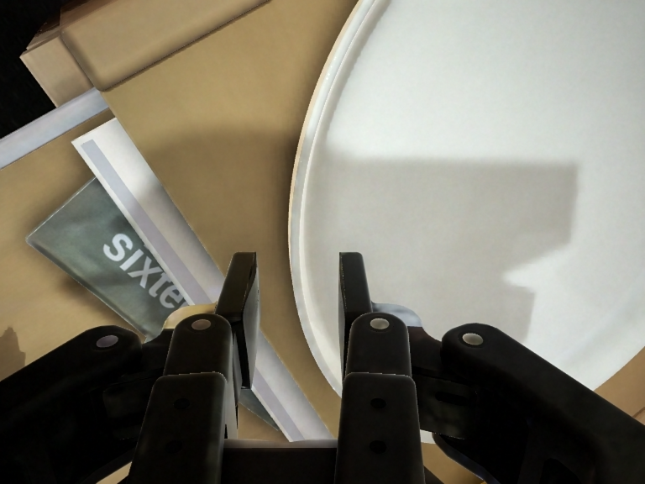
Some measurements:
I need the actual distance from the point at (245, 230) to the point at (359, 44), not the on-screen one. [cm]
7.5 centimetres
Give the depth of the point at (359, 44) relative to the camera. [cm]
17.3 centimetres
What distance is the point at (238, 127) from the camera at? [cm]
17.6 centimetres
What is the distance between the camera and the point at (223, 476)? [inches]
3.1 inches
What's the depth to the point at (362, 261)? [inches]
5.8 inches
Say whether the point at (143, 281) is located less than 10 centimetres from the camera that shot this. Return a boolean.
false
